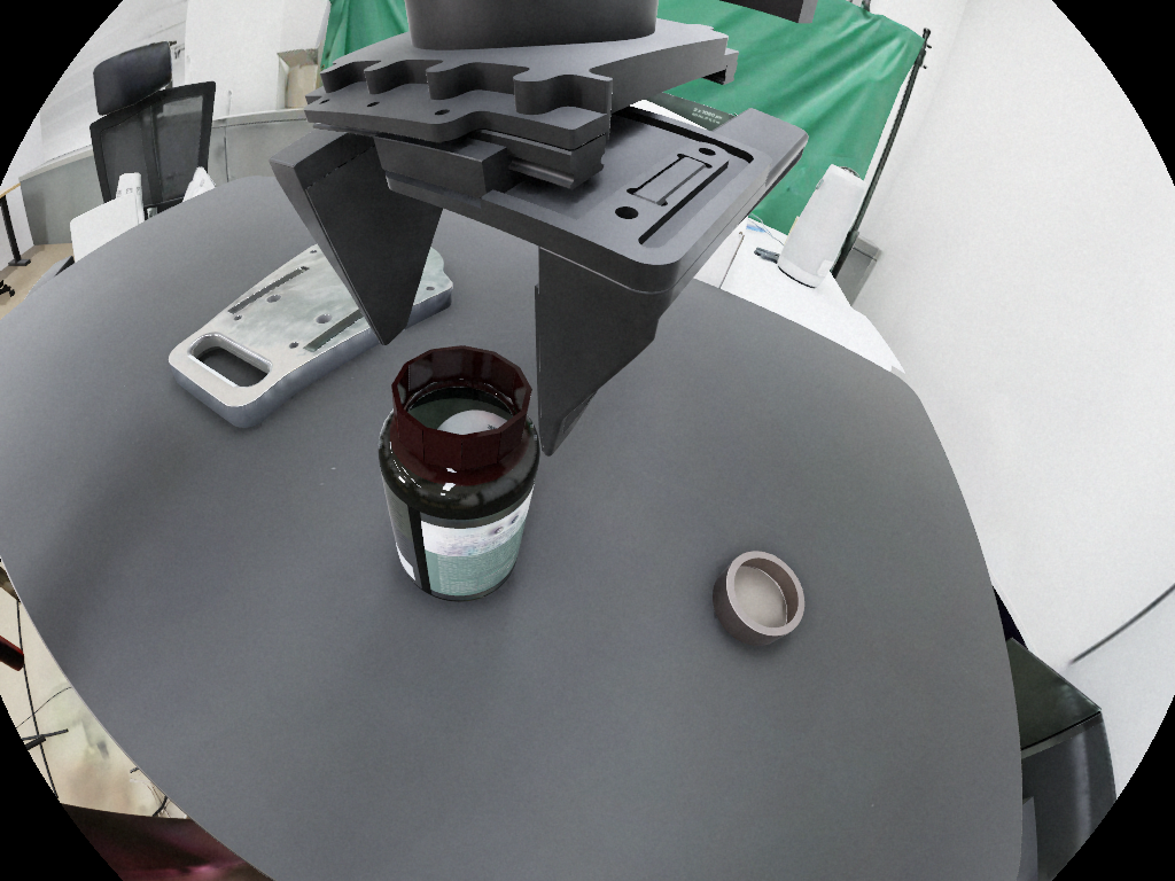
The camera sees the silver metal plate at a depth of 0.29 m.
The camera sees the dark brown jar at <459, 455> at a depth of 0.13 m.
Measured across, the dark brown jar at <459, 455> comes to 0.06 m.
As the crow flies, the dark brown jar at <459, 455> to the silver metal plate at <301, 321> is 0.26 m.
